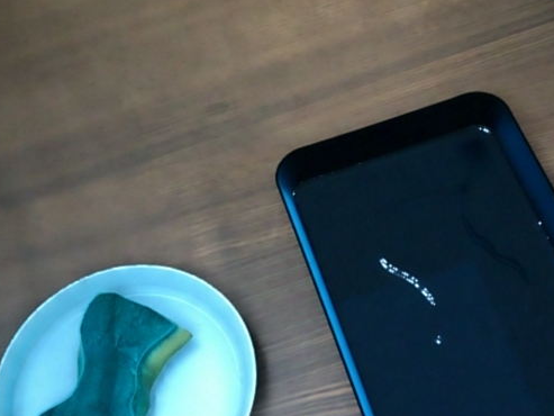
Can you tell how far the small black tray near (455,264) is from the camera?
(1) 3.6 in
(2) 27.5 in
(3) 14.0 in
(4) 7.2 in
(2) 27.5 in
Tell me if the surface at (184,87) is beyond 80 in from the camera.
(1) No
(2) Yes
(1) No
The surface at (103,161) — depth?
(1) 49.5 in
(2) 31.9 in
(2) 31.9 in
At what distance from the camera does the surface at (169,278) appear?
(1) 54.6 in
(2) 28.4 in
(2) 28.4 in
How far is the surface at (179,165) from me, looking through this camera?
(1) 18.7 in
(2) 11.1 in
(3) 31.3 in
(3) 31.3 in
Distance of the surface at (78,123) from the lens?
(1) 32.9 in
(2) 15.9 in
(1) 32.9 in
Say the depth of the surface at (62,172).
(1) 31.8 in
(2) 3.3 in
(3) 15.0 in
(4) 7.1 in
(1) 31.8 in
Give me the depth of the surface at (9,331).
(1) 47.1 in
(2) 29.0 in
(2) 29.0 in
